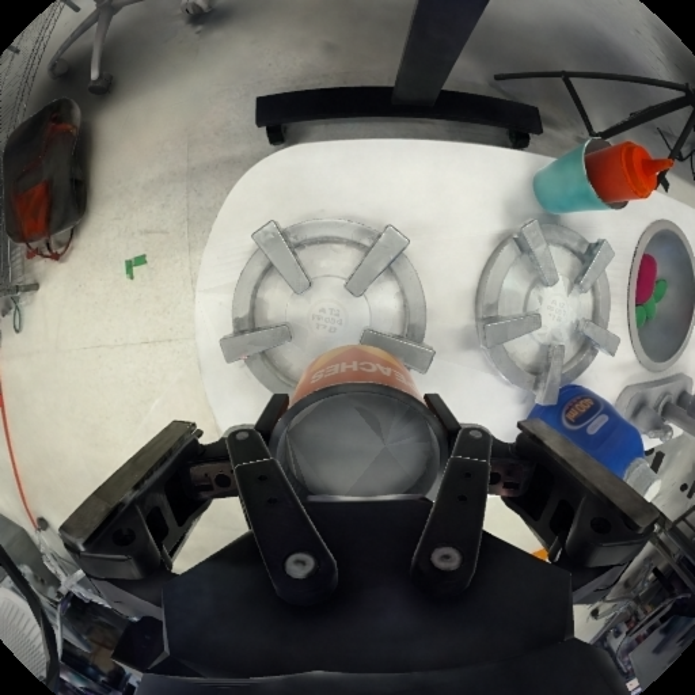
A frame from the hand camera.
Question: What lateral offset separates the faucet handle at <650, 426> from the gripper's fingertips in centimetres?
Answer: Right by 28.6 centimeters.

Question: How far to the side of the end effector does the teal container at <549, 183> lie in centimetres?
Answer: Right by 13.6 centimeters.

Question: how far till the fingertips are even with the gray sink bowl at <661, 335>
Answer in centimetres.
Answer: 10.3 centimeters.

Question: What's the sideways correction so the jaws line up with the gray sink bowl in centimetres?
Answer: Right by 37.8 centimeters.

